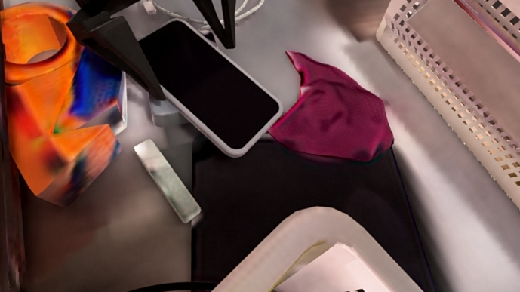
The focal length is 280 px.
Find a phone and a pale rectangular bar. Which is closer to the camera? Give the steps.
Phone: pixel (188, 56), depth ≈ 27.4 cm
Pale rectangular bar: pixel (170, 179), depth ≈ 24.4 cm
Compare the depths: 24.4 < 27.4
Closer to the camera: pale rectangular bar
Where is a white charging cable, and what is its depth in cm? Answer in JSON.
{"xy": [149, 10], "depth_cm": 30.0}
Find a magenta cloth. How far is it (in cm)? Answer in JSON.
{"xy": [336, 96], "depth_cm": 32.3}
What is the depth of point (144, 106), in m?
0.282
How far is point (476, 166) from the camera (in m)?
0.337
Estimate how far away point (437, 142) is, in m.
0.341
